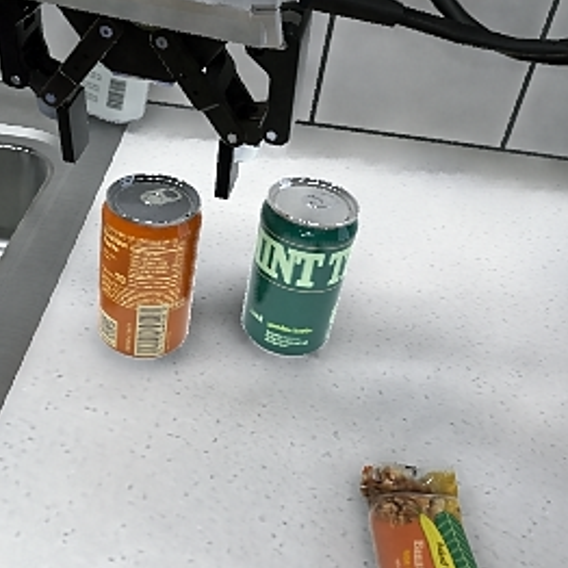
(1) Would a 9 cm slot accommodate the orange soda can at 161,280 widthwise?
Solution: Yes
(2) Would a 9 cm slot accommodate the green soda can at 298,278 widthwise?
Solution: Yes
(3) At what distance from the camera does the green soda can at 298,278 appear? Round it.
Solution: Roughly 41 cm
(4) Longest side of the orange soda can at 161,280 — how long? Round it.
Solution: Roughly 11 cm
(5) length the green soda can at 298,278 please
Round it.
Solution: Roughly 11 cm
